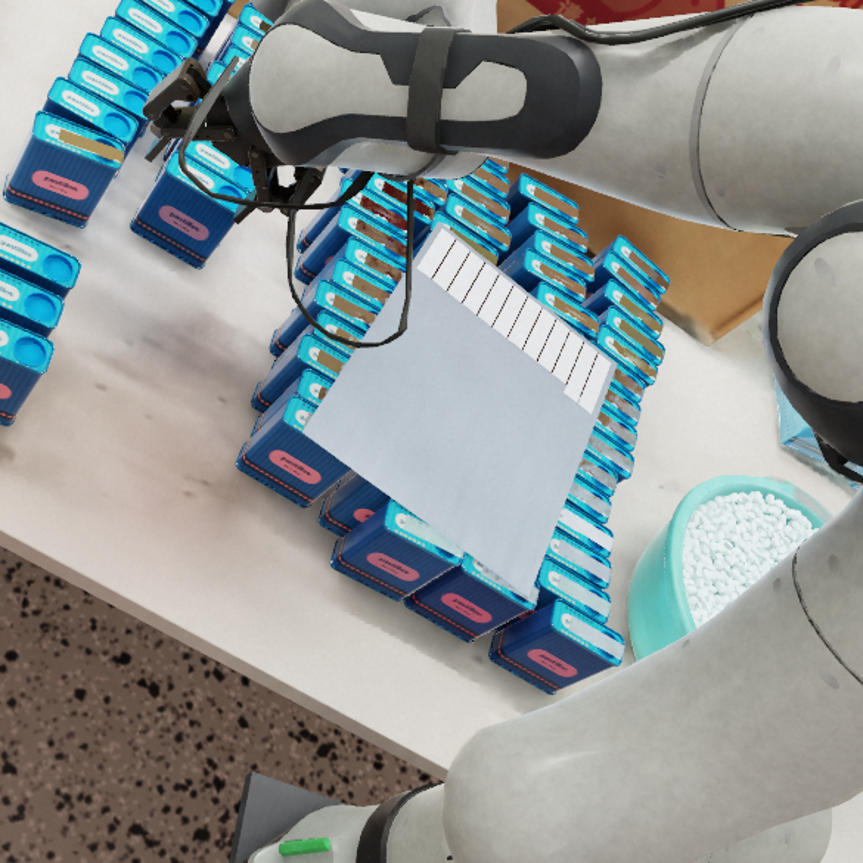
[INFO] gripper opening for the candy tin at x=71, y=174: 3.3 inches
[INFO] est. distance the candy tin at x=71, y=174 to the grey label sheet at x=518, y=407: 18.6 inches
